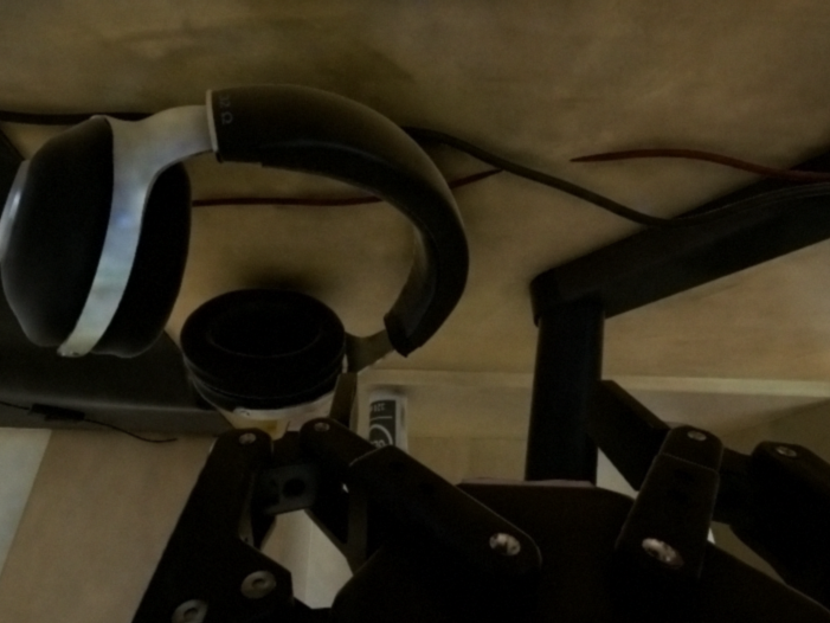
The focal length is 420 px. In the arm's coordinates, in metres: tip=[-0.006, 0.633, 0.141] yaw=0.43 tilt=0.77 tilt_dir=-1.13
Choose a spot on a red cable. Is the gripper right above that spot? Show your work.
Red cable: at (714, 156)
Spot straight below the gripper: (455, 244)
Gap right in the image ≈ 0.115 m
Gap up in the image ≈ 0.026 m
Image right, in the arm's axes = (cos(yaw), sin(yaw)) = (cos(0.43), sin(0.43)) = (0.909, 0.417)
Image up, in the arm's axes = (-sin(yaw), cos(yaw)) = (-0.417, 0.909)
Move = gap right * image right + gap up * image up = 0.115 * (0.909, 0.417) + 0.026 * (-0.417, 0.909) = (0.094, 0.072) m
Target = tip + move = (-0.006, 0.633) + (0.094, 0.072) = (0.088, 0.705) m
Length of the move = sqrt(0.094^2 + 0.072^2) = 0.118 m
Lined up (within 0.02 m)? 0.118 >= 0.02, so no
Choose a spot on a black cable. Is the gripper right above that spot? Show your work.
Black cable: at (613, 207)
Spot straight below the gripper: (455, 244)
Gap right in the image ≈ 0.073 m
Gap up in the image ≈ 0.011 m
Image right, in the arm's axes = (cos(yaw), sin(yaw)) = (cos(0.43), sin(0.43)) = (0.909, 0.417)
Image up, in the arm's axes = (-sin(yaw), cos(yaw)) = (-0.417, 0.909)
Move = gap right * image right + gap up * image up = 0.073 * (0.909, 0.417) + 0.011 * (-0.417, 0.909) = (0.062, 0.040) m
Target = tip + move = (-0.006, 0.633) + (0.062, 0.040) = (0.056, 0.673) m
Length of the move = sqrt(0.062^2 + 0.040^2) = 0.074 m
Lined up (within 0.02 m)? 0.074 >= 0.02, so no
